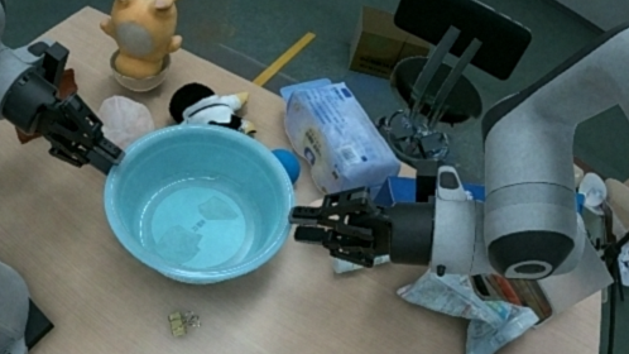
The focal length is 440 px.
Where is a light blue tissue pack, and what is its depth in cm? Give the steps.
Position in the image: (323, 137)
Edge pixels: (305, 159), (367, 115)
Size in the image = √((367 − 305)² + (159 − 115)²) = 76 px
Physical size ≈ 12.4 cm
Depth = focal length × physical size ÷ size in the image = 440 × 12.4 ÷ 76 = 71.8 cm
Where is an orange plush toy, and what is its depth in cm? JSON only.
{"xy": [140, 28], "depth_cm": 66.2}
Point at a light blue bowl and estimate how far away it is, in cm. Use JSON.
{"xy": [193, 202], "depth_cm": 64.9}
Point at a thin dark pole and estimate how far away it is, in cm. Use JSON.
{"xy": [614, 247], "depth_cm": 125.6}
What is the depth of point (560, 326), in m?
0.60
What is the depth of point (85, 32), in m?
0.88
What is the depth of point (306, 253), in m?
0.63
